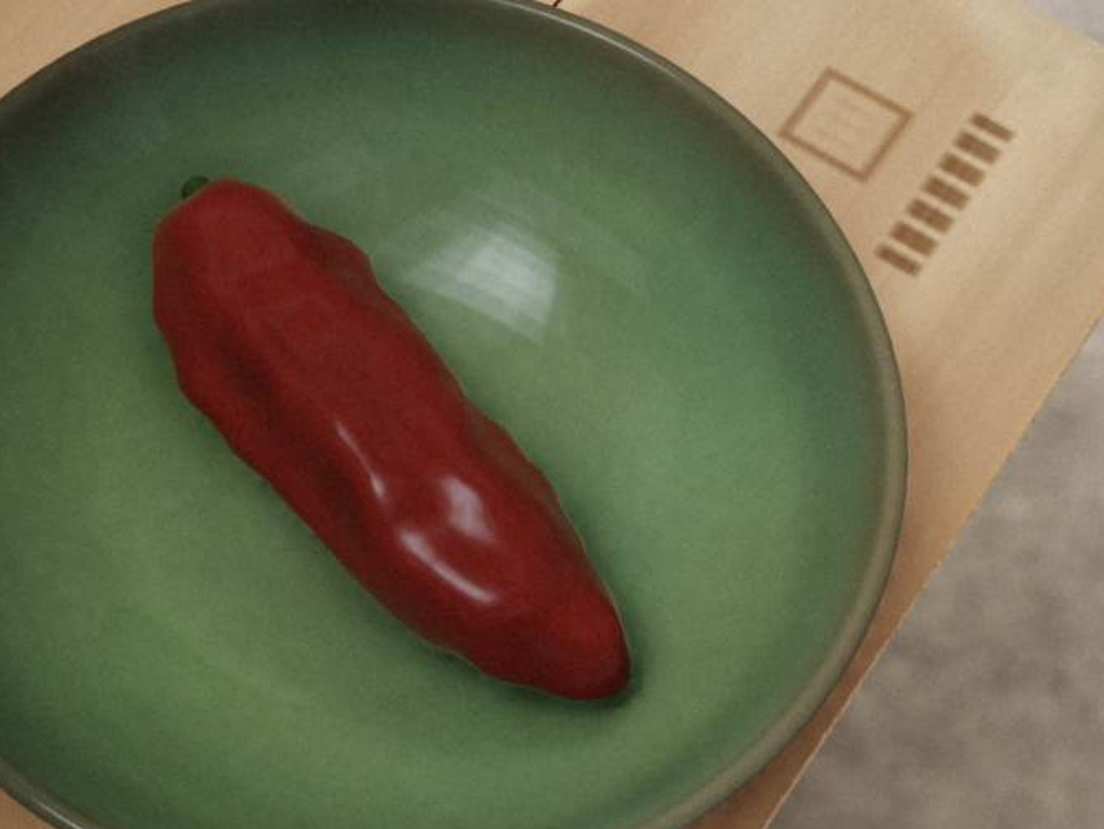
What's the distance to the red pepper at pixel (465, 561) from the camera position? (Unit: cm) Round it. Answer in JSON.
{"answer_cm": 39}
Quick check: width of the red pepper at pixel (465, 561)? (Unit: cm) Round it. Answer in JSON.
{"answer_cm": 4}
Give an estimate of the overall length of the red pepper at pixel (465, 561). (Unit: cm) Round it. Answer in JSON.
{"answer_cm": 13}
